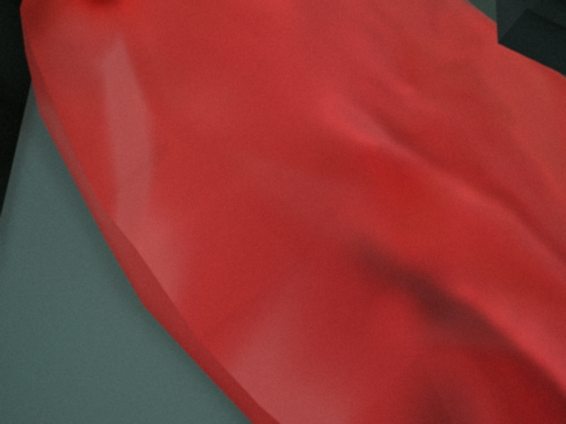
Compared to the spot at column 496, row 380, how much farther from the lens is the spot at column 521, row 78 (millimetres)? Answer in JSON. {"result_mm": 88}
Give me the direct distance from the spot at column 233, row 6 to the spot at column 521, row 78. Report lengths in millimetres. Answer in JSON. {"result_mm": 131}
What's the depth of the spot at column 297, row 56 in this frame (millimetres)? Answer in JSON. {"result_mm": 625}
